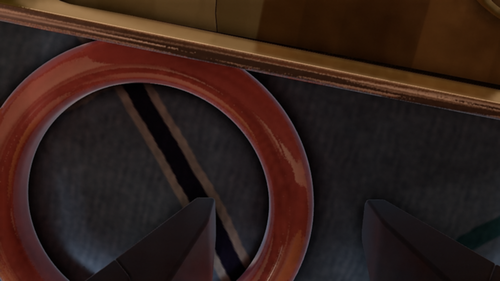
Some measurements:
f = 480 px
Looking at the image, does the point at <50, 257> sit to the right of the end effector?
a. No b. Yes
a
Could you estimate how far the point at <475, 210> is from the fingertips of the gripper?
a. 0.01 m b. 0.05 m c. 0.02 m d. 0.10 m
b
Say whether the point at <368, 162> is left of the gripper.
a. No b. Yes
a
